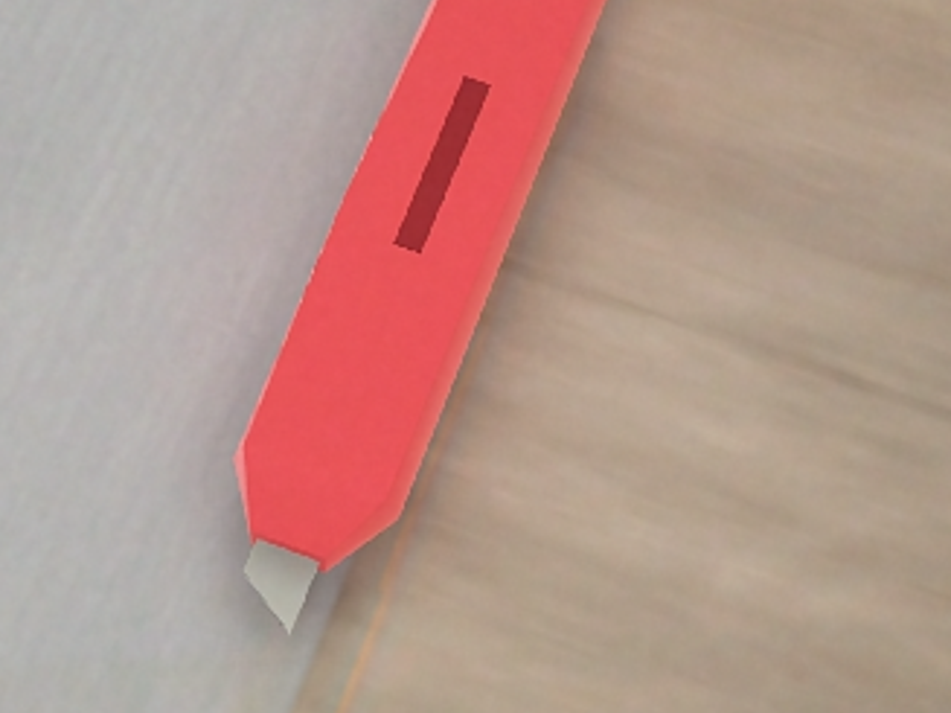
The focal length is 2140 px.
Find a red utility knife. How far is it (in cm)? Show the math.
Position in the image: (507, 80)
Edges: (329, 235), (485, 300)
Size in pixels = √((485 − 329)² + (300 − 235)²) = 169 px
Physical size ≈ 2.9 cm
Distance from the camera = focal length × physical size / size in pixels = 2140 × 2.9 / 169 = 36.7 cm
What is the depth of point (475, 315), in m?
0.367
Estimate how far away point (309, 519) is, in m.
0.350
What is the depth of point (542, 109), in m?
0.374
